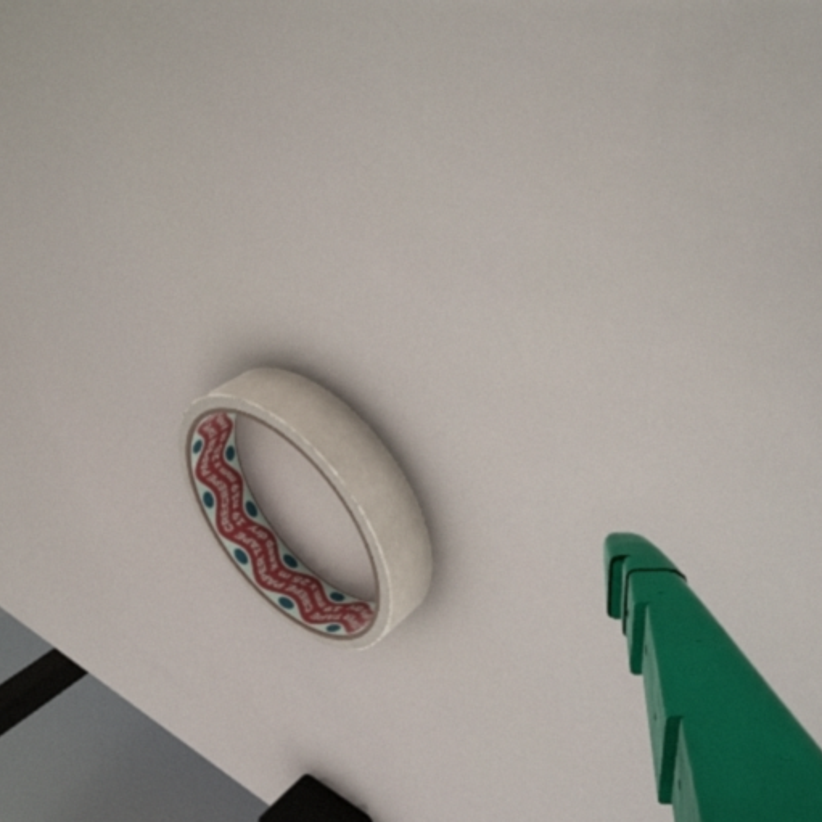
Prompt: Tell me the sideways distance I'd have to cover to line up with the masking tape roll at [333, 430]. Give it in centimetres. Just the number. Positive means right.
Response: -5.1

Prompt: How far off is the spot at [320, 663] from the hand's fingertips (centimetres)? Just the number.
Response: 23.8

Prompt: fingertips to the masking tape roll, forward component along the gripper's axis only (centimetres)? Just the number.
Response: 10.5

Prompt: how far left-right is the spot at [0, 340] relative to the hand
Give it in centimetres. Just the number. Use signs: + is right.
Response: -21.4

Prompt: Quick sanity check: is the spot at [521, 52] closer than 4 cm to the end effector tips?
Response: no

